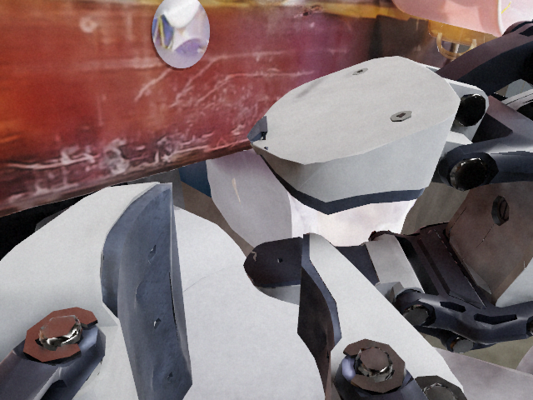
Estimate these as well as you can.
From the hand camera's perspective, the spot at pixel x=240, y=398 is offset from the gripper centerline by 8 inches down.
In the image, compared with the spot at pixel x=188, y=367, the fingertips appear higher.
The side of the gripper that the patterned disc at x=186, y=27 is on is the left.
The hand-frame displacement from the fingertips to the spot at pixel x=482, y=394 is 6 inches to the right, 7 inches down and 3 inches forward.
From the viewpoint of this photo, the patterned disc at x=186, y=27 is 12 inches away.
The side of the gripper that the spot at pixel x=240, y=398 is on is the left.
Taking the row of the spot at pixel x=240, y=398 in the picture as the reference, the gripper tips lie above it.
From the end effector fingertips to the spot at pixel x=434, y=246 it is 3 inches.
